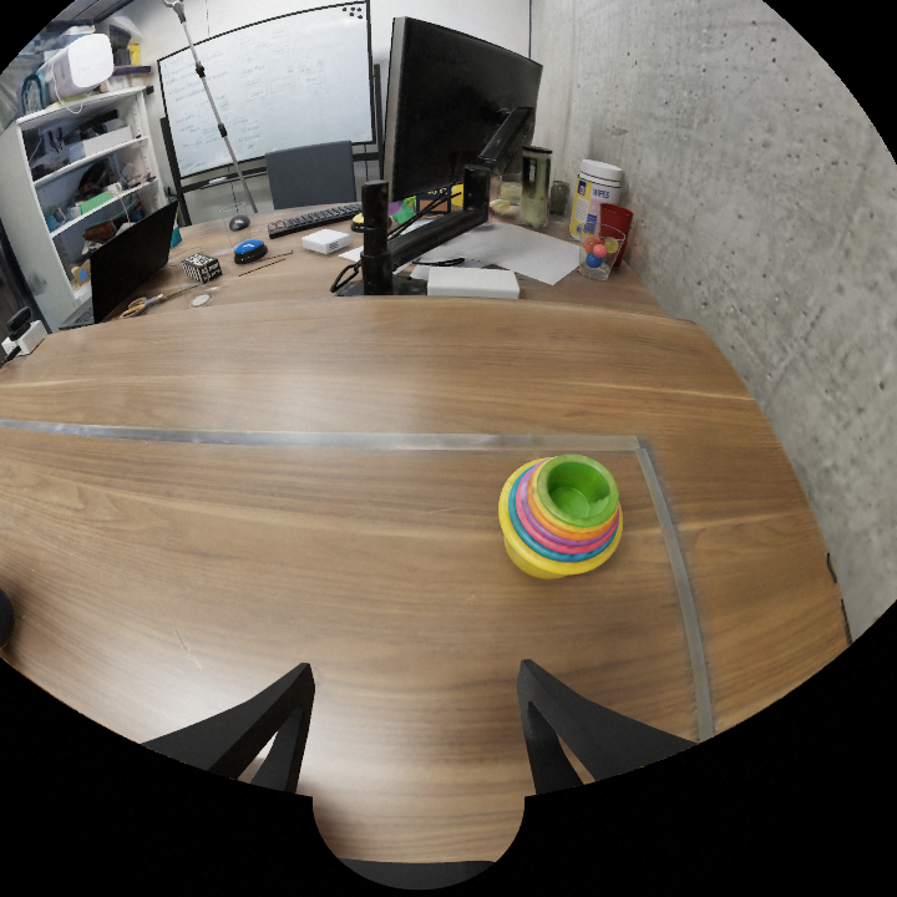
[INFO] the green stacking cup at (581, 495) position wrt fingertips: 0.11 metres to the right, 0.02 metres up, 0.13 metres forward
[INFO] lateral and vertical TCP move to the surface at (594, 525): 0.10 metres to the right, 0.02 metres up
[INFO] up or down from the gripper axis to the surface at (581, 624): down
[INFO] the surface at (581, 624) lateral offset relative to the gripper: 0.11 metres to the right
